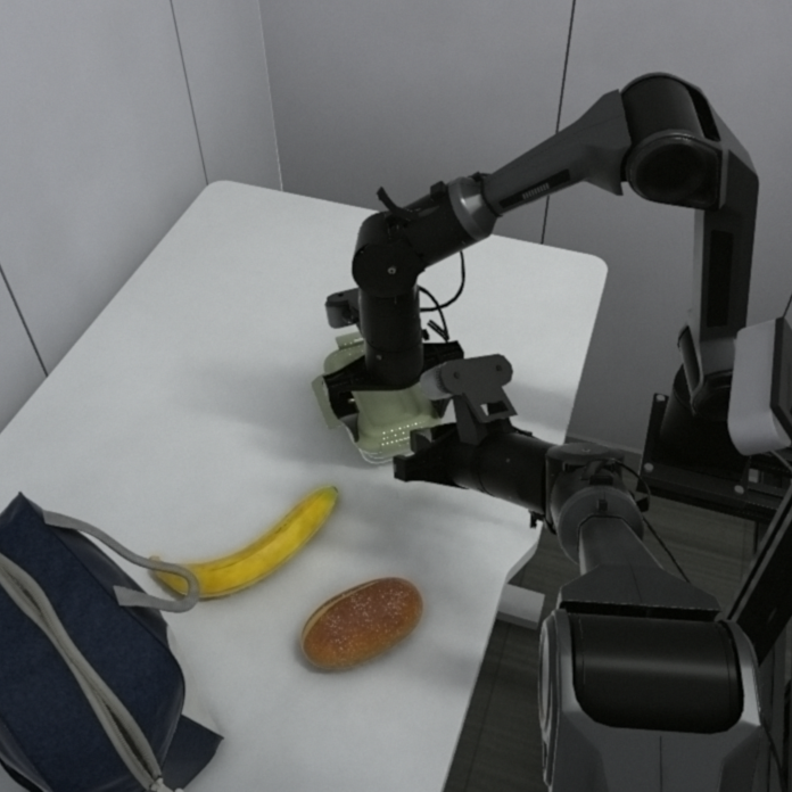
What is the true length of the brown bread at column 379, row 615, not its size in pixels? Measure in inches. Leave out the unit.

4.7

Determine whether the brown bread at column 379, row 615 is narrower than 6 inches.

yes

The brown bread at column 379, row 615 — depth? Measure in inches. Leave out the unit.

31.3

